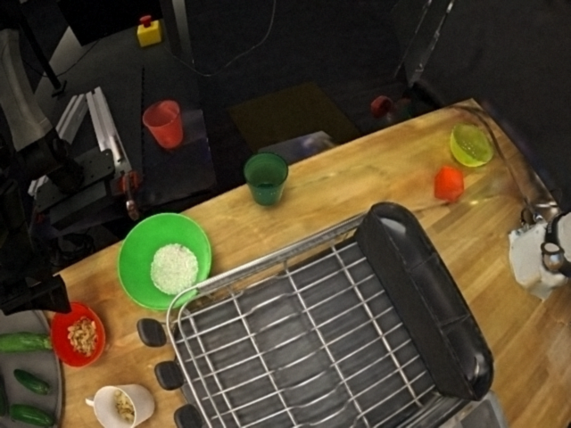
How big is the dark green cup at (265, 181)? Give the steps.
Physical size ~ 9.8 cm
Edge pixels: (265, 151), (265, 205)
Size in the image = 205 - 151 = 54 px
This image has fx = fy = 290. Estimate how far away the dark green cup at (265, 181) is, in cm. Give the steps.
Distance = focal length * physical size / size in the image = 290 * 9.8 / 54 = 52.6 cm
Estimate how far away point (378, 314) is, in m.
0.425
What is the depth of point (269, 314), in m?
0.426
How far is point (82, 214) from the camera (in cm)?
47.3
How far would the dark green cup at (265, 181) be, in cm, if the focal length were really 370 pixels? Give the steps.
Distance = focal length * physical size / size in the image = 370 * 9.8 / 54 = 67.1 cm
